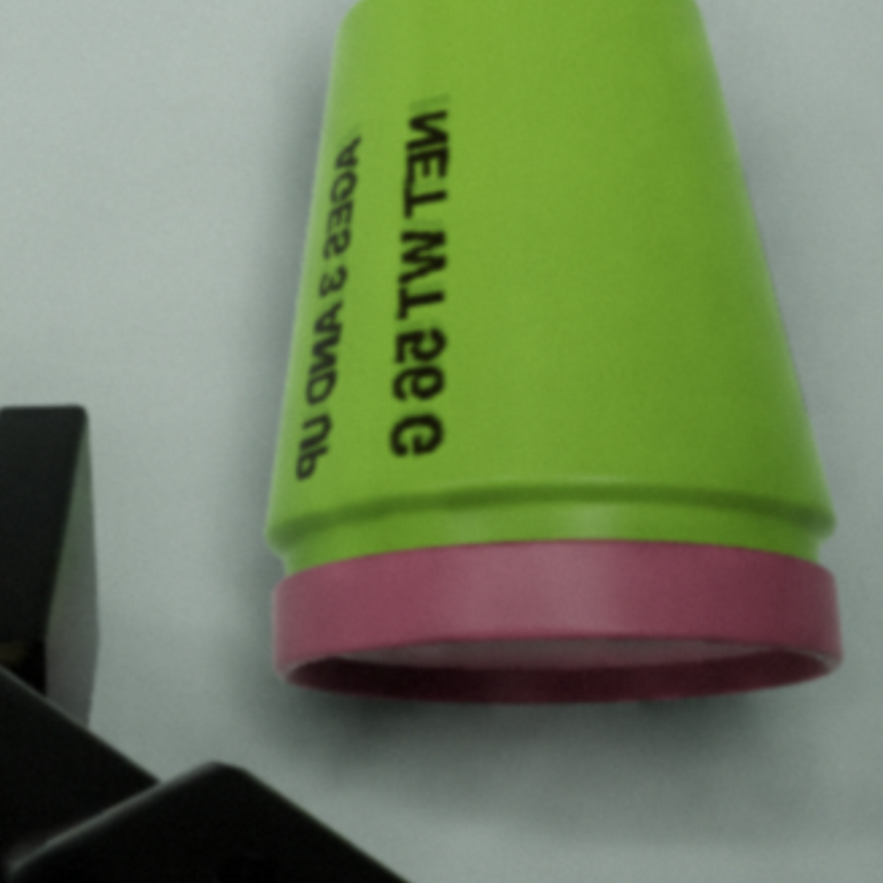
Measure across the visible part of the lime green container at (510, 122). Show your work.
True span ≈ 3.9 cm
Opposite edges: (301, 264), (766, 253)
Apparent span = √((766 − 301)² + (264 − 253)²) = 465 px
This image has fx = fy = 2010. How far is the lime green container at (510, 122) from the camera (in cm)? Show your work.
Distance from the camera = focal length × true span ÷ apparent span = 2010 × 3.9 ÷ 465 = 16.9 cm
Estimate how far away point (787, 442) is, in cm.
15.8
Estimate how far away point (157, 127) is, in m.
0.202
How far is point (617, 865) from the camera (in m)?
0.187
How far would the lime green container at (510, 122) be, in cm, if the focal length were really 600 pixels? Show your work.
Distance from the camera = focal length × true span ÷ apparent span = 600 × 3.9 ÷ 465 = 5.0 cm
